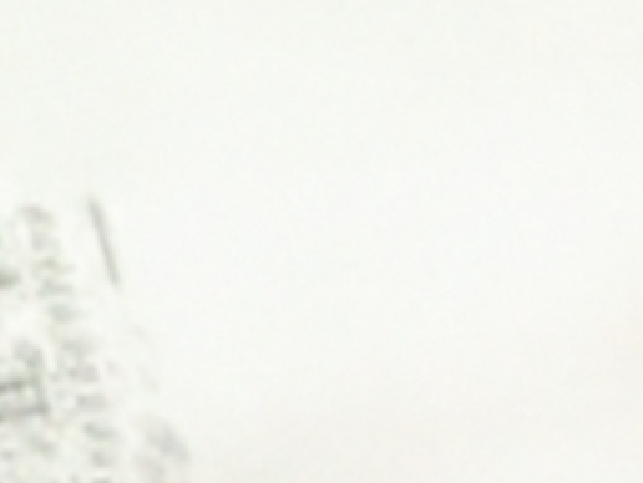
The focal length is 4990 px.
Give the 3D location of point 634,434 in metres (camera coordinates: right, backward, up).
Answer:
(0.050, -0.790, -0.031)

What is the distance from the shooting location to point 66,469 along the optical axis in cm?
76.5

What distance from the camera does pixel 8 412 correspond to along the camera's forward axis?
2.512 feet

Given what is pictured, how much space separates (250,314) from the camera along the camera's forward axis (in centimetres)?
78.0

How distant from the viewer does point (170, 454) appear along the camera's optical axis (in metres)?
0.770

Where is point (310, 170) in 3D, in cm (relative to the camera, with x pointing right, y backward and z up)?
(-0.2, -79.1, 1.1)

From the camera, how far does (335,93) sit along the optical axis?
0.796 m

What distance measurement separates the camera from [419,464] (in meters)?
0.779

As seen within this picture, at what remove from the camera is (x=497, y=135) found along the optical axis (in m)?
0.801

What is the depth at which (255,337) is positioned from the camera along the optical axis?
0.779 m

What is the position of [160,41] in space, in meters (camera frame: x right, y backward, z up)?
(-0.025, -0.791, 0.032)

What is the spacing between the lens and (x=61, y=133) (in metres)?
0.782
